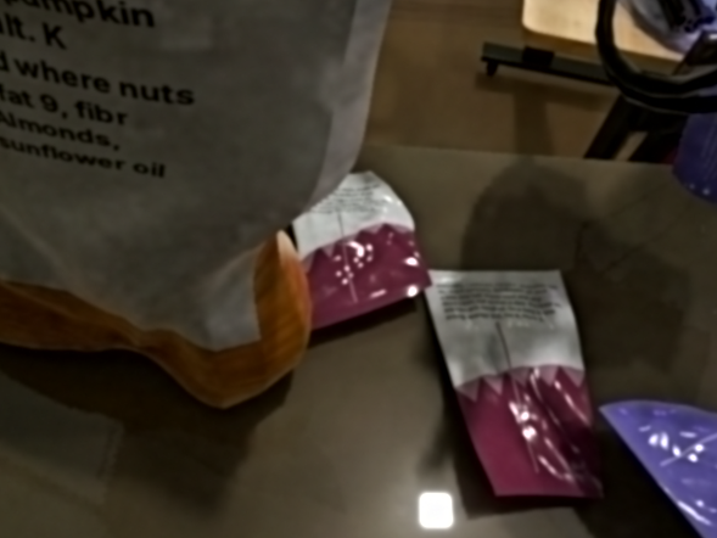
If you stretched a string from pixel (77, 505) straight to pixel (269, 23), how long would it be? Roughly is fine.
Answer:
roughly 0.21 m
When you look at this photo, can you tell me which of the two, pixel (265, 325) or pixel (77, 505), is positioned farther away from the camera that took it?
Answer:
Pixel (77, 505).
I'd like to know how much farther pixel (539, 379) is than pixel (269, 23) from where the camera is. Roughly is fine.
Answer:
Pixel (539, 379) is 0.16 m farther back.
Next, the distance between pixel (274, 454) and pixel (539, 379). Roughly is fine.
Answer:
About 0.12 m.
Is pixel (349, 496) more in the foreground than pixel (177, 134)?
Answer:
Nope.
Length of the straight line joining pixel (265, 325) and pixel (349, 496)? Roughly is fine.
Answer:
I'd say 0.09 m.
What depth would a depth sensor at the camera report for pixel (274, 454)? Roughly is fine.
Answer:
0.23 m, roughly.
